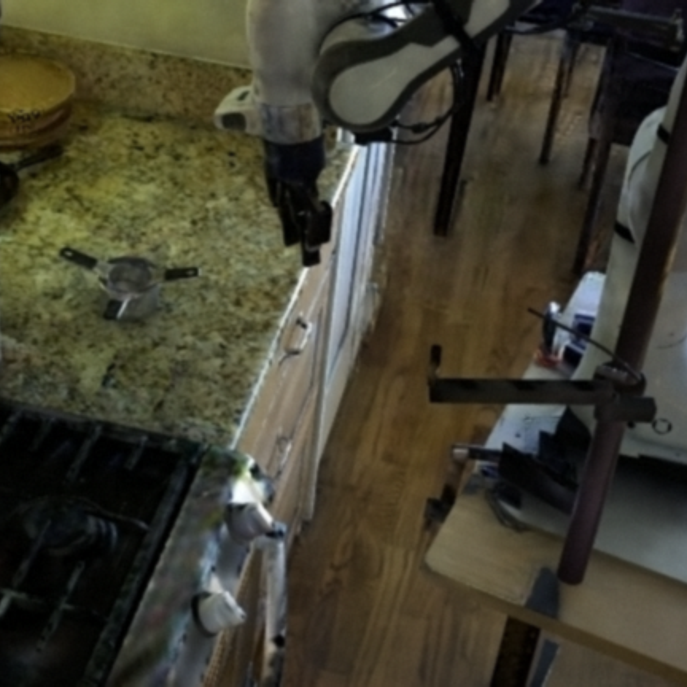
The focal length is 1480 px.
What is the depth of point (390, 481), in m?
3.07
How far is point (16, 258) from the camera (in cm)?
208.1
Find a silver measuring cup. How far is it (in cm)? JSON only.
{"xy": [118, 304], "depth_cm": 192.5}
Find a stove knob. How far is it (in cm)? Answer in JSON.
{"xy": [228, 614], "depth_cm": 157.9}
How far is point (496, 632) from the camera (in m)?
2.77
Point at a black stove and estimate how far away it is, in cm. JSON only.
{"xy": [100, 654], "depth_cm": 151.3}
